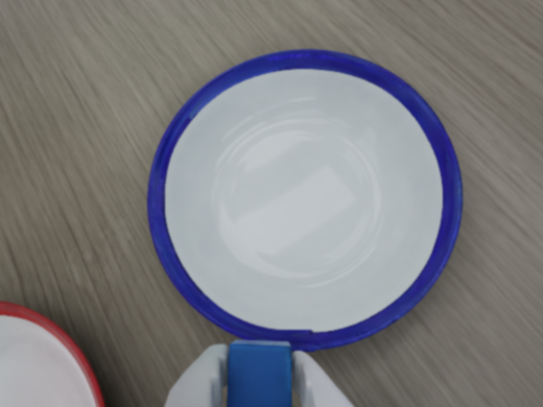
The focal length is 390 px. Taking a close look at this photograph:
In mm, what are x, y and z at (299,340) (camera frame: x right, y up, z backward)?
(10, -54, -160)

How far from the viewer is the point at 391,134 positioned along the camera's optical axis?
19.4 cm

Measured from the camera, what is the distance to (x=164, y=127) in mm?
233

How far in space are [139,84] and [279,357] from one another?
0.195 m

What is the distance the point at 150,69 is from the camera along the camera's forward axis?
0.245m

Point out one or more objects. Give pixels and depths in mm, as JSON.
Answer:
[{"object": "white dish", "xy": [336, 153], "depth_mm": 206}, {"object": "blue block", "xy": [261, 384], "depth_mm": 122}]

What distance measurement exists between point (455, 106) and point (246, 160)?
4.61 inches

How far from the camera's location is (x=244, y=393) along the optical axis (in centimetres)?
12.2

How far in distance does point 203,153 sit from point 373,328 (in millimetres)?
117

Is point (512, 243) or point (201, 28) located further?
point (201, 28)

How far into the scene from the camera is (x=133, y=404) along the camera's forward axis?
0.195 meters

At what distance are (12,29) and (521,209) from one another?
35.1 cm

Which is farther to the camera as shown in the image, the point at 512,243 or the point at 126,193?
the point at 126,193

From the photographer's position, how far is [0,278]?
22.1 cm

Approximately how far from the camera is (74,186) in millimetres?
230

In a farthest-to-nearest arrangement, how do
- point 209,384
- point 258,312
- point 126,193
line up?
point 126,193, point 258,312, point 209,384

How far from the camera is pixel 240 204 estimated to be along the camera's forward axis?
20.5cm

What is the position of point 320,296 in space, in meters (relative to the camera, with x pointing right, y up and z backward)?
(0.022, -0.042, -0.183)
